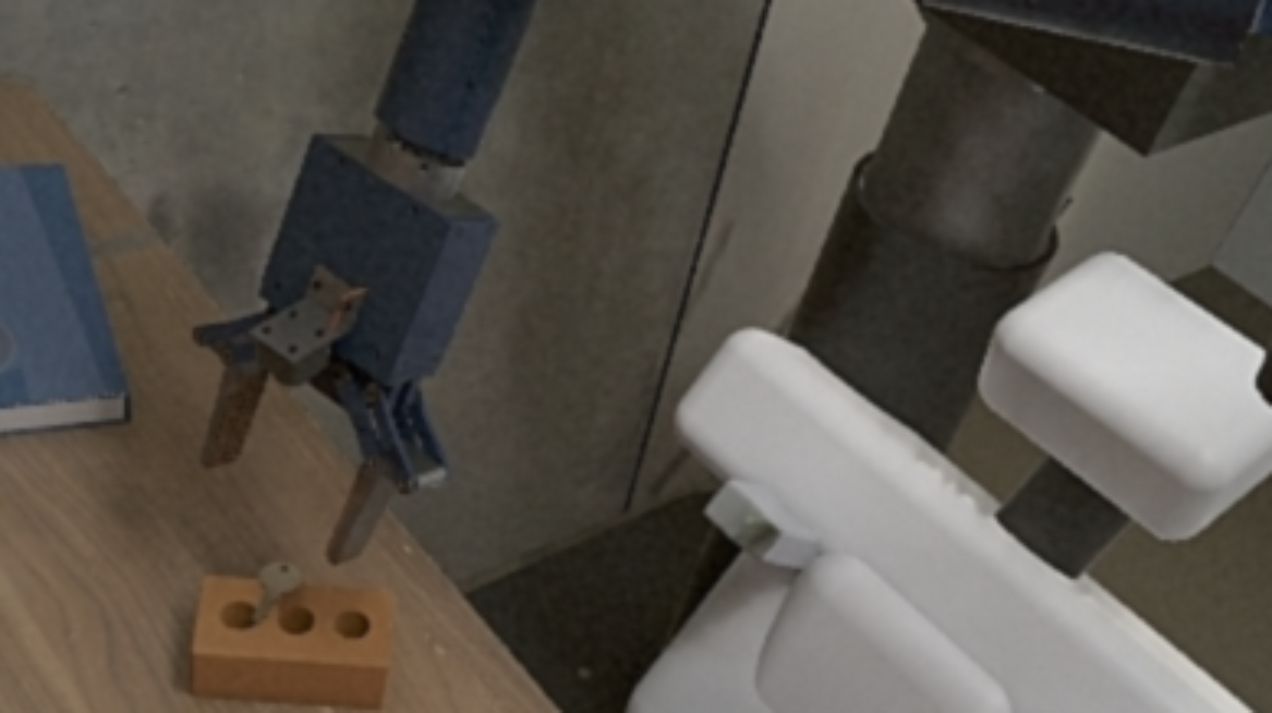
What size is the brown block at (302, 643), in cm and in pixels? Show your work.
True size ≈ 10.1 cm
Endpoints: (193, 635), (392, 650)
Size in the image = √((392 − 193)² + (650 − 635)²) = 200 px
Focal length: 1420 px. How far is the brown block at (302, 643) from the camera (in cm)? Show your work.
Distance from the camera = focal length × true size ÷ size in the image = 1420 × 10.1 ÷ 200 = 71.7 cm
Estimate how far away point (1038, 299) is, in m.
0.88
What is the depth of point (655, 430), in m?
2.07
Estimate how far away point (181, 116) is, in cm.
121.7
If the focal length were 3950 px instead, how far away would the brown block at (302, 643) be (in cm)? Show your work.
Distance from the camera = focal length × true size ÷ size in the image = 3950 × 10.1 ÷ 200 = 199.5 cm
